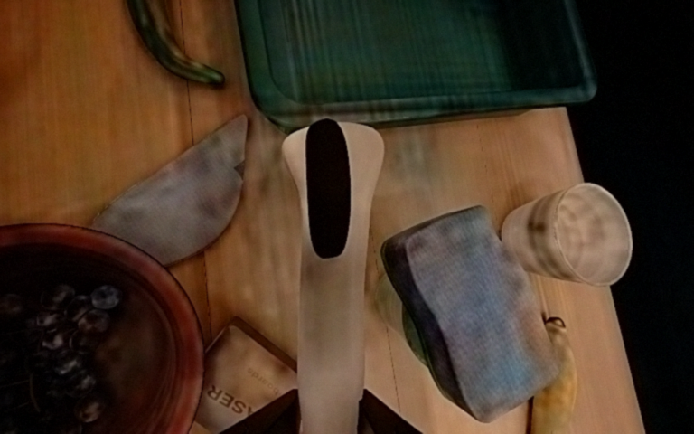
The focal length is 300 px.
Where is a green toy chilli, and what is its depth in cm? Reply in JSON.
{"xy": [158, 39], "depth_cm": 23.9}
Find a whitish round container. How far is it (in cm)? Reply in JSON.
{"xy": [564, 239], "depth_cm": 33.9}
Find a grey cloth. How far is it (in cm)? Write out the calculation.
Position in the image: (191, 212)
Opposite edges: (163, 166), (215, 242)
Size in the image = √((215 - 163)² + (242 - 166)²) = 92 px
Actual size ≈ 7.2 cm
Distance = focal length · actual size / size in the image = 300 · 7.2 / 92 = 23.5 cm
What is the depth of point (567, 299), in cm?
34.7
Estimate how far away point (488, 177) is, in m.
0.341
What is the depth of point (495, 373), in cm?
17.2
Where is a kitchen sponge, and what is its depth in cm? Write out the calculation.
Position in the image: (473, 292)
Opposite edges: (432, 218), (515, 407)
Size in the image = √((515 - 432)² + (407 - 218)²) = 206 px
Actual size ≈ 11.7 cm
Distance = focal length · actual size / size in the image = 300 · 11.7 / 206 = 17.0 cm
